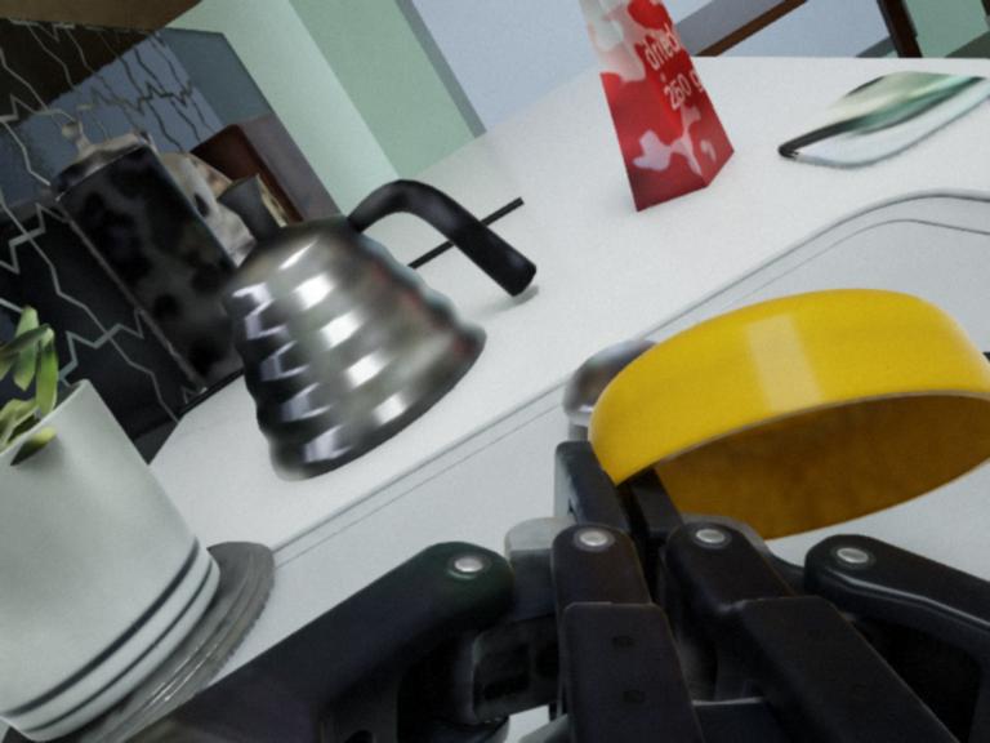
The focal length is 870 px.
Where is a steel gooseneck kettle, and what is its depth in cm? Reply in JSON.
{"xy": [356, 374], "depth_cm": 47.6}
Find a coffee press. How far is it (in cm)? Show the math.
Pixel: (123, 204)
Opposite edges: (132, 295), (214, 233)
Span in pixels = sqrt((214 - 132)**2 + (295 - 233)**2) = 103 px
True span ~ 9.8 cm
Depth = focal length * true span / span in pixels = 870 * 9.8 / 103 = 82.8 cm
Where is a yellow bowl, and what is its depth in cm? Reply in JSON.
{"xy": [844, 396], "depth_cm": 12.7}
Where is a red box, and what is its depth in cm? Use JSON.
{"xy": [651, 92], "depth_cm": 52.5}
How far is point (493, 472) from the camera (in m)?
0.365
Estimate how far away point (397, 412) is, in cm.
47.6
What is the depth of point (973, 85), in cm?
43.7
